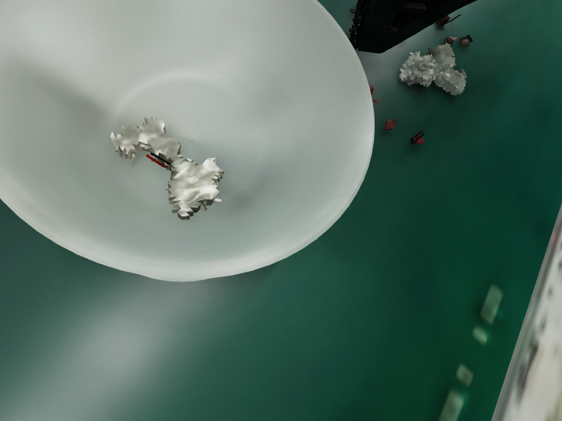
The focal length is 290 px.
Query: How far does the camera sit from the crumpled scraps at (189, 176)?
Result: 77 mm.
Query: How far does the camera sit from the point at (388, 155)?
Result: 156 mm.
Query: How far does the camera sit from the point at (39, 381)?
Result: 86 mm.
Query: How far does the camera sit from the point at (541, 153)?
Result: 192 mm.
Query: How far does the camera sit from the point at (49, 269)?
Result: 95 mm.
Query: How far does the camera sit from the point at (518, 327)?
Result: 149 mm.
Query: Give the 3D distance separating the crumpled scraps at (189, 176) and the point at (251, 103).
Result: 36 mm.
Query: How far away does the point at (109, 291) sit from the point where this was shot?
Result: 99 mm.
